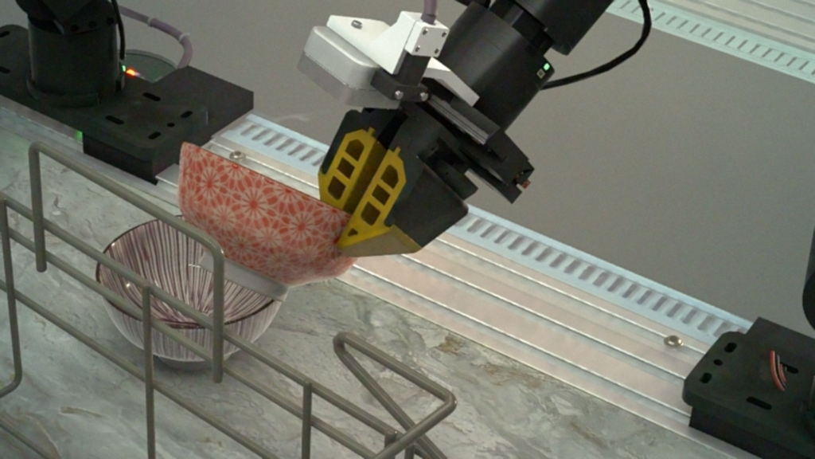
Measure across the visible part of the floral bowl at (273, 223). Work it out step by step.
Actual size: about 9.7 cm
Opposite edges: (176, 197), (346, 272)
Size in the image = sqrt((346 - 176)^2 + (272 - 197)^2) = 186 px
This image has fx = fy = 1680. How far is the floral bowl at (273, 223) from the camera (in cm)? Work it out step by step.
Distance from the camera = focal length * actual size / size in the image = 1680 * 9.7 / 186 = 87.6 cm
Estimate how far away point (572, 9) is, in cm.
85.2
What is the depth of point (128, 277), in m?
0.83
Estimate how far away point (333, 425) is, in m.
0.98
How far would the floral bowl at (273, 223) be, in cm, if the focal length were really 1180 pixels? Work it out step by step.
Distance from the camera = focal length * actual size / size in the image = 1180 * 9.7 / 186 = 61.5 cm
